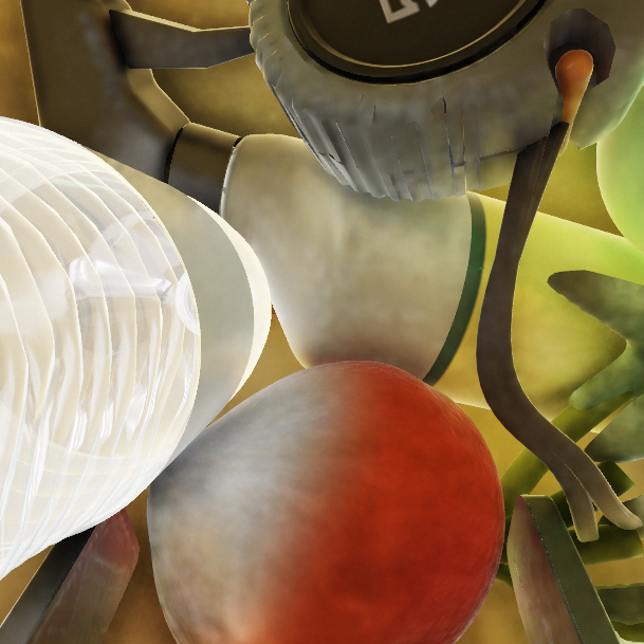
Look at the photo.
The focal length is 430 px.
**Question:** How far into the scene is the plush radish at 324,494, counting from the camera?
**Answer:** 76 mm.

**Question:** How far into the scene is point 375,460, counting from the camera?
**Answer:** 77 mm.

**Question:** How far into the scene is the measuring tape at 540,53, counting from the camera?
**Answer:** 62 mm.

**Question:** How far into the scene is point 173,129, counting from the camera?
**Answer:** 120 mm.

